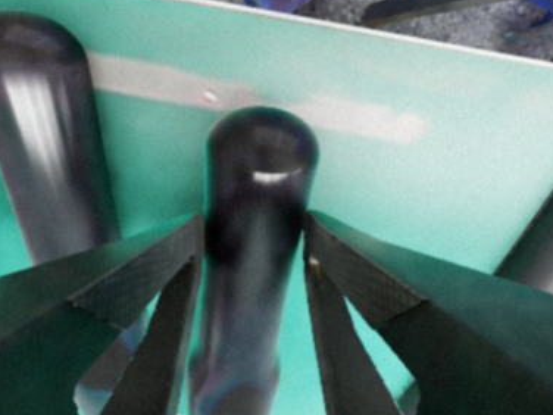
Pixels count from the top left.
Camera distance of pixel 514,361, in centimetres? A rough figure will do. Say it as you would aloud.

two centimetres

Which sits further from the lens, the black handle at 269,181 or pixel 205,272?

pixel 205,272

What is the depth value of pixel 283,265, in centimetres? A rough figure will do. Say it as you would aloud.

nine centimetres

